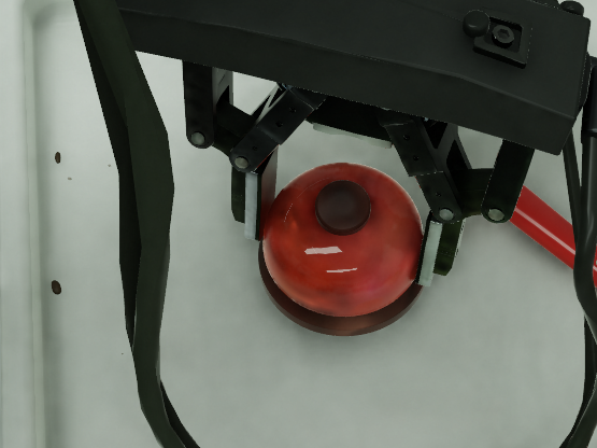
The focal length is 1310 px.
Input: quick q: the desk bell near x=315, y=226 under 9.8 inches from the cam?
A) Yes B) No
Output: B
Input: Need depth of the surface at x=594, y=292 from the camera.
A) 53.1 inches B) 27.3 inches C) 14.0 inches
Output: C
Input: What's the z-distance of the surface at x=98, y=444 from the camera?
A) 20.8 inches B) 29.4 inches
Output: A
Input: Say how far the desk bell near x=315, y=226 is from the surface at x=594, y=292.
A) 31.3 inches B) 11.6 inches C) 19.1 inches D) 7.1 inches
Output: D
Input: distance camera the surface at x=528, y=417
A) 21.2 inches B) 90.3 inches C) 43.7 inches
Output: A
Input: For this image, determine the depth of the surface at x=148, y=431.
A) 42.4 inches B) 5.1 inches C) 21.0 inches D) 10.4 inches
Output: C
